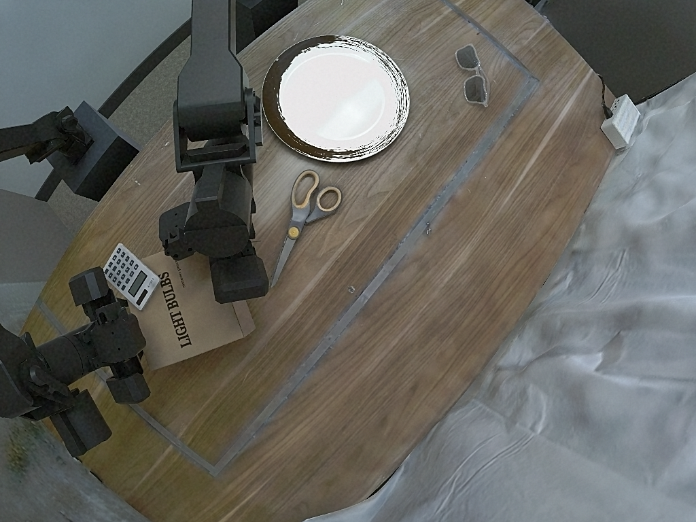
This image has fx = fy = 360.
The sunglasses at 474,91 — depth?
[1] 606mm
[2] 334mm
[1] 606mm
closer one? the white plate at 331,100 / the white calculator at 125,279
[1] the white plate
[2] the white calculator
[2] the white calculator
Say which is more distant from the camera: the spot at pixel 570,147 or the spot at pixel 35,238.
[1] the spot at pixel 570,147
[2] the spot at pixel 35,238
[2] the spot at pixel 35,238
